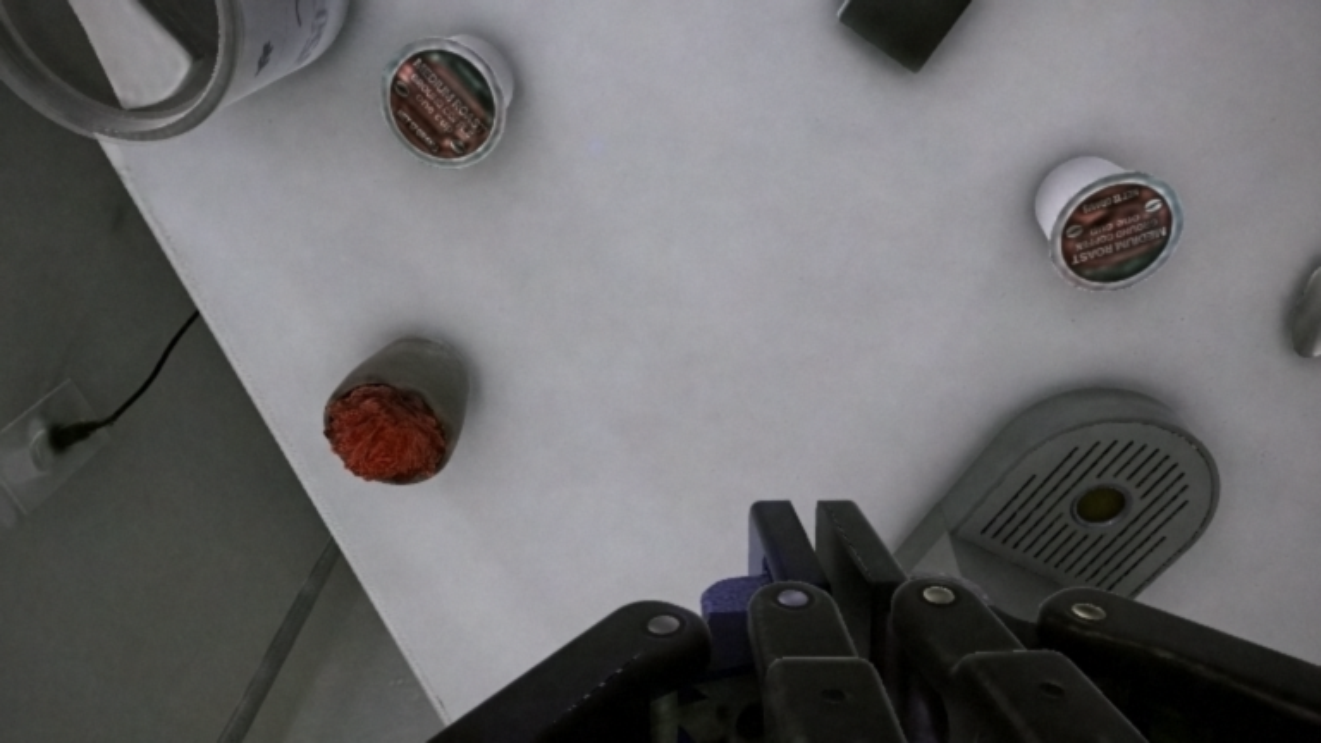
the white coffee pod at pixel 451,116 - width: 5 cm
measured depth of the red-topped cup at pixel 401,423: 40 cm
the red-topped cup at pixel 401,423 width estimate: 8 cm
